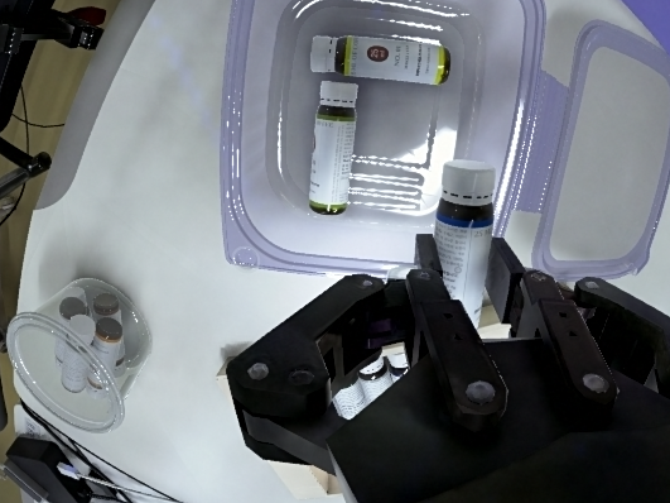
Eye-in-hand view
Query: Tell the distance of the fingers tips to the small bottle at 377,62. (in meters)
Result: 0.114 m.
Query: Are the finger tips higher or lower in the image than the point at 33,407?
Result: Higher.
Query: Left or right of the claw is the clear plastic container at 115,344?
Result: Left.
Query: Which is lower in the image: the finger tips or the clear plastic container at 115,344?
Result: The clear plastic container at 115,344.
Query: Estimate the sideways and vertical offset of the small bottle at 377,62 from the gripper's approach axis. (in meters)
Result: Left by 0.037 m; up by 0.084 m.
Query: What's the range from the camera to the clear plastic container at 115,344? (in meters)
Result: 0.240 m.
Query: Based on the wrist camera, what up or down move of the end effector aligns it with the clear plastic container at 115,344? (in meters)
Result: Down by 0.093 m.
